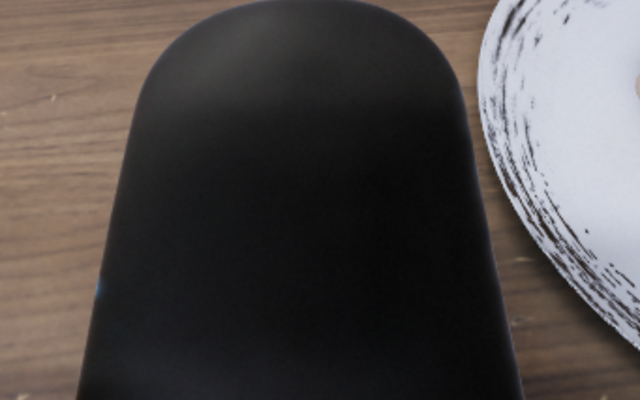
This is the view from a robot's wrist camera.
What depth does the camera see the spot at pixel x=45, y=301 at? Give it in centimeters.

Around 20.5 cm.

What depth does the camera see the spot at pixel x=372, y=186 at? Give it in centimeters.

8.5 cm.

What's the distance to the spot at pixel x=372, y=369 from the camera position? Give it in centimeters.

Estimated at 7.2 cm.

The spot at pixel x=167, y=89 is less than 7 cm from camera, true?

No.

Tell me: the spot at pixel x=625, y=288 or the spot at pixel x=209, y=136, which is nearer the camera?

I'd say the spot at pixel x=209, y=136.

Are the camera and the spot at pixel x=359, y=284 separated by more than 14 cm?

No.

